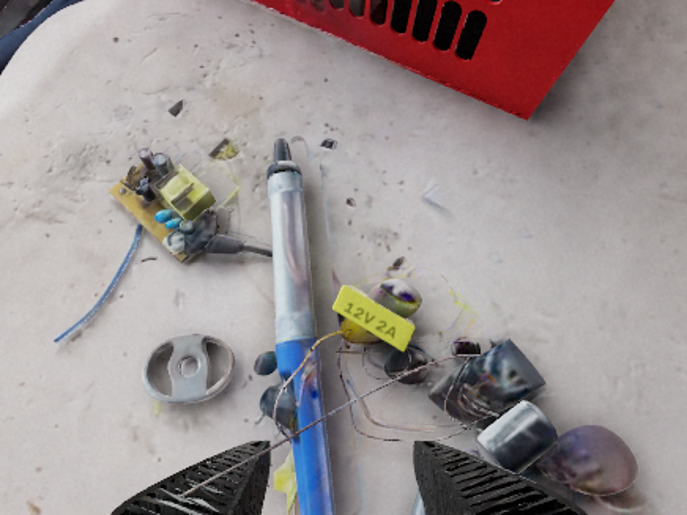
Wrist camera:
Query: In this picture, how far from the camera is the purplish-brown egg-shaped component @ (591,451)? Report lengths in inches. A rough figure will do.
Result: 7 inches
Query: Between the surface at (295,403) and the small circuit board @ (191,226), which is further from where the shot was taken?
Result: The small circuit board @ (191,226)
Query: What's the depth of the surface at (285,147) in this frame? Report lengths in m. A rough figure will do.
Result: 0.22 metres
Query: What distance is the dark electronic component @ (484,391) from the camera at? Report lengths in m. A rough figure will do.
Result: 0.18 metres
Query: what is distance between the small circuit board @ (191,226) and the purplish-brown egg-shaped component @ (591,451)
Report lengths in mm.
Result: 196 millimetres
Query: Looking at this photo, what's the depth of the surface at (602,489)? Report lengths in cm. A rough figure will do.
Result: 17 centimetres
